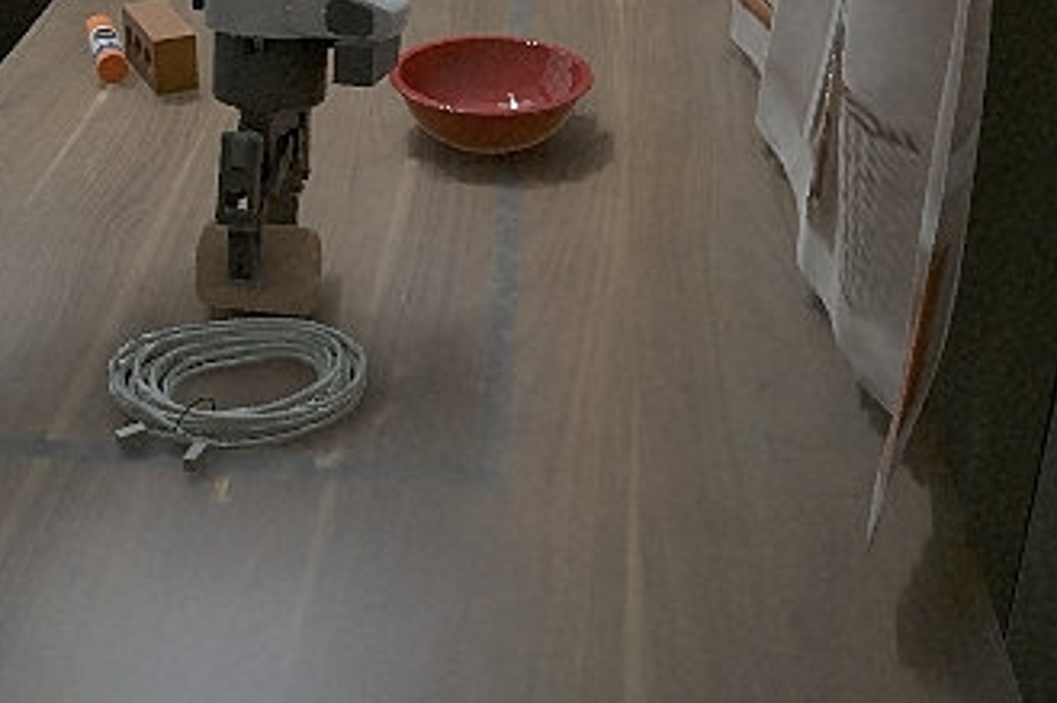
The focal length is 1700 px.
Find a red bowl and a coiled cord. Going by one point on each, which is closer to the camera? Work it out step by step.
Red bowl: at (502, 104), depth ≈ 145.0 cm
Coiled cord: at (319, 341), depth ≈ 109.4 cm
Depths: 109.4 < 145.0
Closer: coiled cord
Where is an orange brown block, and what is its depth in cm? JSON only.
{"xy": [175, 52], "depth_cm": 147.7}
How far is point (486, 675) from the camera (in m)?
0.838
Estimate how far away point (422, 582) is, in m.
0.901
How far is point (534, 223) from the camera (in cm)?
126.6
